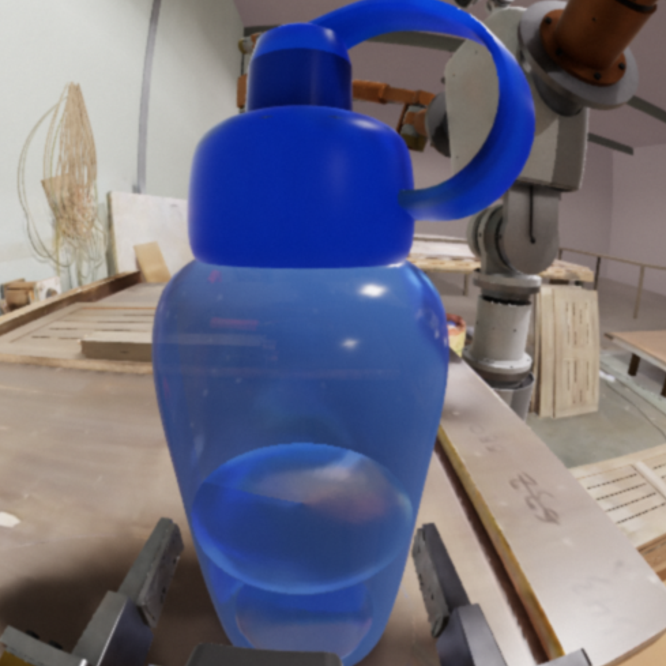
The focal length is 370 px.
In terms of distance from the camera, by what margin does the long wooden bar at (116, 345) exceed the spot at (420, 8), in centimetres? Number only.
41
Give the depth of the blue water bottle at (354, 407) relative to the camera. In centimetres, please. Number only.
8
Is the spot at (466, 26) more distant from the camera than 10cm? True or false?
False.
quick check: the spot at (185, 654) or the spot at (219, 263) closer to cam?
spot at (219, 263)
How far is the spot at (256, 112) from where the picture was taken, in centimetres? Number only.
7
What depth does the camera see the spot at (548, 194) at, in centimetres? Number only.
48
